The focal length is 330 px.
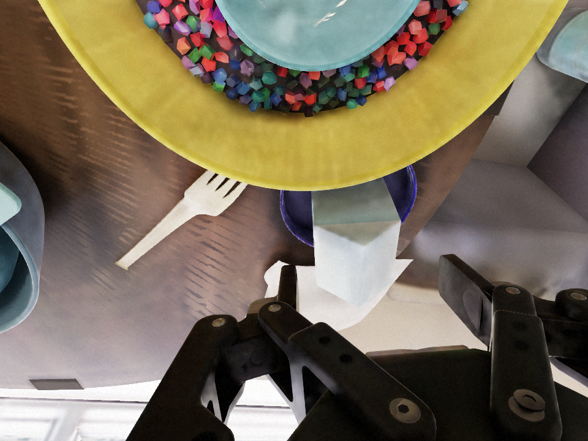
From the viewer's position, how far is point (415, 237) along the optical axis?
2.396 ft

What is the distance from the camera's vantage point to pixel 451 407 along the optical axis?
2.81 inches

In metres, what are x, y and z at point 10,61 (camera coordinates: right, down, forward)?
(-0.146, -0.082, 0.178)

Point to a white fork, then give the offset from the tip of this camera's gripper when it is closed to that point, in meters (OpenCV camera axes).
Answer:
[213,206], offset (-0.090, -0.036, 0.057)

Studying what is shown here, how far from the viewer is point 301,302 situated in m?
0.30

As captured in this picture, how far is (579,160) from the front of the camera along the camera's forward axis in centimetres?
87.3

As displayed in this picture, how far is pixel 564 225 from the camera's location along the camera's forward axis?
31.35 inches

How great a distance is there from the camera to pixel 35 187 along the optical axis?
0.21m

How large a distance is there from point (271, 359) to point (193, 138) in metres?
0.10

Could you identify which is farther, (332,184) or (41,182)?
(41,182)

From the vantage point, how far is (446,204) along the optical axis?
79.4 centimetres

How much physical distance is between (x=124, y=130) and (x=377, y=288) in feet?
0.59

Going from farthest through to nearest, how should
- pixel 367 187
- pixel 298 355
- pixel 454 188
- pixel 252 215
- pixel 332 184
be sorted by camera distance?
pixel 454 188 > pixel 252 215 > pixel 367 187 > pixel 332 184 > pixel 298 355

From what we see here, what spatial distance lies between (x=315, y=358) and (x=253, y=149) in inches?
4.14

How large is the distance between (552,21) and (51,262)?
0.34 meters

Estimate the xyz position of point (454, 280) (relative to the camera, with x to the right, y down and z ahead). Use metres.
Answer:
(0.071, 0.027, 0.142)

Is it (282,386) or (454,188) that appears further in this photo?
(454,188)

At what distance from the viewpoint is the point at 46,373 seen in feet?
1.25

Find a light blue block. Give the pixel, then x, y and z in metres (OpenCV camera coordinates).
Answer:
(358, 247), at (0.033, 0.014, 0.169)
